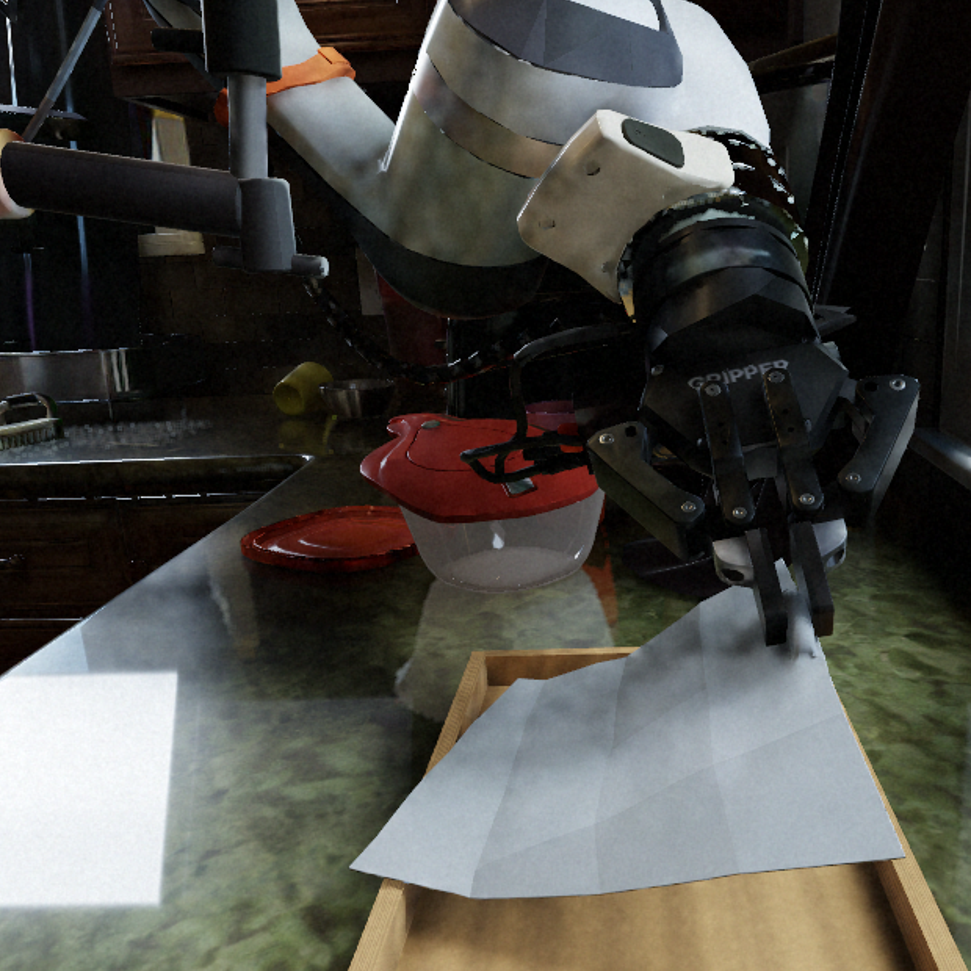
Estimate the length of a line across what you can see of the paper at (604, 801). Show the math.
Actual span ≈ 15.7 cm
Endpoints: (402, 881), (842, 708)
Span in pixels = √((842 − 402)² + (881 − 708)²) = 473 px
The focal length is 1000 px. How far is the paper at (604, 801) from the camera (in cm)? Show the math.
Depth = focal length × actual span / span in pixels = 1000 × 15.7 / 473 = 33.2 cm
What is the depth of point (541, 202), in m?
0.419
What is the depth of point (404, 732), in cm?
50.2
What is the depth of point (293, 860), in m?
0.398
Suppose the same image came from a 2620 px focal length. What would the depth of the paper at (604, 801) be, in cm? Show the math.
Depth = focal length × actual span / span in pixels = 2620 × 15.7 / 473 = 87.0 cm
